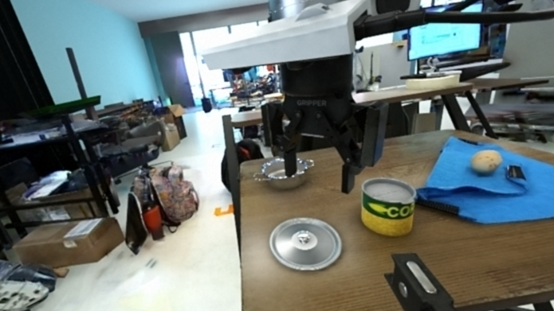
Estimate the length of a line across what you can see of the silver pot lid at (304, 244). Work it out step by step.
Physical size ≈ 9.7 cm
Endpoints: (269, 244), (341, 244)
Apparent size = 341 - 269 = 72 px
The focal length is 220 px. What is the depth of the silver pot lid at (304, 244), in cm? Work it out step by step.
Distance from the camera = focal length · physical size / apparent size = 220 · 9.7 / 72 = 29.6 cm
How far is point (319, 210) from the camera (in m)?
0.367
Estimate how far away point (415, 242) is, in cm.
27.9
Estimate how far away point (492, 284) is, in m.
0.218
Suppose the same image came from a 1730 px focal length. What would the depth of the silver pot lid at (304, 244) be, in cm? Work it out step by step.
Distance from the camera = focal length · physical size / apparent size = 1730 · 9.7 / 72 = 233.1 cm
